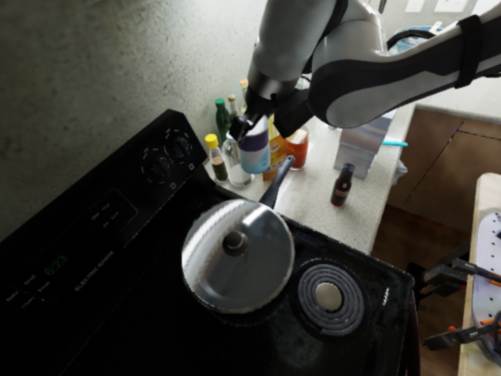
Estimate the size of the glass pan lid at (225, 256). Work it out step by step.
Real span ≈ 26.8 cm
Edge pixels: (179, 256), (294, 256)
Apparent span = 294 - 179 = 115 px
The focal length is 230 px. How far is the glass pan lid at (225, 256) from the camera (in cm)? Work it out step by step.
Depth = focal length × real span / apparent span = 230 × 26.8 / 115 = 53.6 cm
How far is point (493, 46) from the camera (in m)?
0.21
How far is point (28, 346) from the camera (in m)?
0.42
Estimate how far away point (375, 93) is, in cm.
26.2
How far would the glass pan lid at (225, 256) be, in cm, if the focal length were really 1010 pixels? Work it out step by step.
Depth = focal length × real span / apparent span = 1010 × 26.8 / 115 = 235.4 cm
